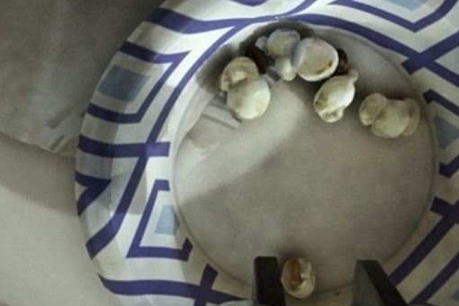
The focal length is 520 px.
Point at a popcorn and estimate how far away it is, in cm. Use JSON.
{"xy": [303, 284], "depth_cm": 19.6}
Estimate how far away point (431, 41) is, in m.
0.17
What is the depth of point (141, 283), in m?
0.17
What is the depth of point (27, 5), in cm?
17.6
